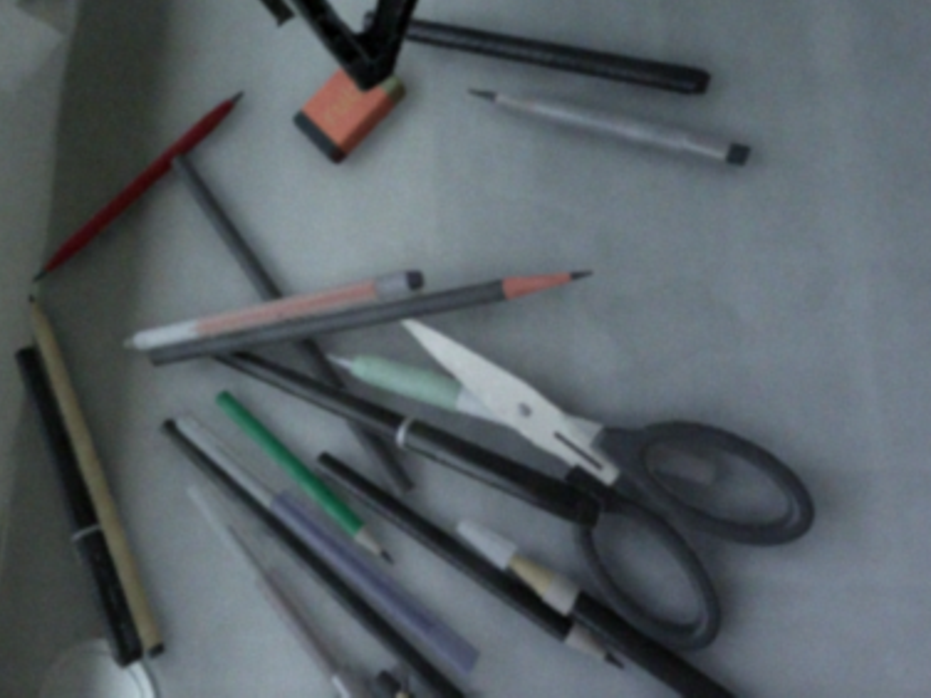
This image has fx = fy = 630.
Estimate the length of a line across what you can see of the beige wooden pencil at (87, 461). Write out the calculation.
Actual span: about 16.7 cm
Opposite edges: (29, 298), (157, 655)
Span in the image = sqrt((157 - 29)^2 + (655 - 298)^2) = 379 px
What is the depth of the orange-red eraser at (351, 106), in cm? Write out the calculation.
Actual span: about 2.9 cm
Opposite edges: (326, 81), (373, 128)
Span in the image = sqrt((373 - 326)^2 + (128 - 81)^2) = 66 px
Distance = focal length * actual span / span in the image = 630 * 2.9 / 66 = 27.7 cm
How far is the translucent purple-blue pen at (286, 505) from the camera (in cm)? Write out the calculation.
Actual span: about 13.8 cm
Opposite edges: (181, 416), (472, 665)
Span in the image = sqrt((472 - 181)^2 + (665 - 416)^2) = 383 px
Distance = focal length * actual span / span in the image = 630 * 13.8 / 383 = 22.7 cm
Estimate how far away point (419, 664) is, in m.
0.204
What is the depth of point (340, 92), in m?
0.259
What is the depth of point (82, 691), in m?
0.247
